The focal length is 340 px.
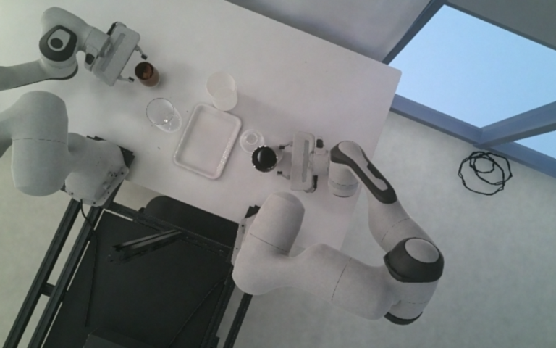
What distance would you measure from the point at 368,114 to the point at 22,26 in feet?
4.21

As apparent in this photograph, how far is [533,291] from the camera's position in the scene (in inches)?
78.76

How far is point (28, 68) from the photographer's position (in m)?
1.06

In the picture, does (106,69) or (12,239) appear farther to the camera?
(12,239)

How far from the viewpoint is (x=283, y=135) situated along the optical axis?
1.24m

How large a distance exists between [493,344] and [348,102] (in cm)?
172.8

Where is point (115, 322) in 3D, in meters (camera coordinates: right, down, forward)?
(-0.552, 0.505, 1.156)

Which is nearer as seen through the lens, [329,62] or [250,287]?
[250,287]

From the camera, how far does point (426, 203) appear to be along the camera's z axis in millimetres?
2012

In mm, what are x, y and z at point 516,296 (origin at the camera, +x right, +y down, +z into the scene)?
(1397, 714, 1992)

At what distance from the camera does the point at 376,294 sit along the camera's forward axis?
0.68 metres

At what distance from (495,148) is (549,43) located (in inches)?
39.64

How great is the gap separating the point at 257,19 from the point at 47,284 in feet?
3.94

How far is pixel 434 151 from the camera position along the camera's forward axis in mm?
2046

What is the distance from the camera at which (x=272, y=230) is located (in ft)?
2.54

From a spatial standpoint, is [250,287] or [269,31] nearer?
[250,287]

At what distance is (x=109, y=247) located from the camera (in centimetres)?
117.8

